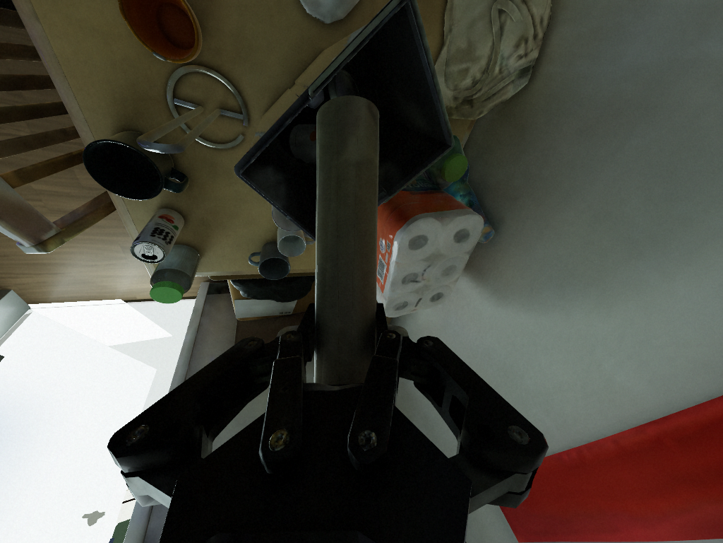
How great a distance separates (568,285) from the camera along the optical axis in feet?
1.495

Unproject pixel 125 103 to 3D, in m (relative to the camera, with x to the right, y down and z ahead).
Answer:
(-0.435, -0.309, 0.401)

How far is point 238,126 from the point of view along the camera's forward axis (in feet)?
1.550

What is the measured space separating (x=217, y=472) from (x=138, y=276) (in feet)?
6.341

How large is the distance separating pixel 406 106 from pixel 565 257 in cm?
44.7

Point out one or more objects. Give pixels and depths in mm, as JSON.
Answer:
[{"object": "cardboard tube", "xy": [339, 235], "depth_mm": 138}, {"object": "chair", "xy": [17, 225], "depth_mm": 395}, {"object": "dark green mug", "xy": [144, 168], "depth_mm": 465}, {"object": "metal paper towel holder", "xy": [155, 134], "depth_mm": 248}, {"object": "can", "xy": [161, 229], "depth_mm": 469}]

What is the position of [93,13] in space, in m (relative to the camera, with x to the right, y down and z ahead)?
(-0.410, -0.393, 0.333)

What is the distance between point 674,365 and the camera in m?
0.338

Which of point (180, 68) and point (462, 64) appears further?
point (462, 64)

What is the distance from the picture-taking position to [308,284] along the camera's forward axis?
118.0cm

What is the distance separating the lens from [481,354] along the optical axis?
25.59 inches

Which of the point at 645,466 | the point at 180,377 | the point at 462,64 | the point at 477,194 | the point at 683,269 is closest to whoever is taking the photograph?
the point at 683,269

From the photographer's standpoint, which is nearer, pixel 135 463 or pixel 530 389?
pixel 135 463

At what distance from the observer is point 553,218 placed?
18.80 inches

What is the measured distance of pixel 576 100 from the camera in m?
0.436

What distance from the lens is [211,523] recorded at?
0.171ft

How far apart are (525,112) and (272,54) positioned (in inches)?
22.63

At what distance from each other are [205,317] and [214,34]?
143.2cm
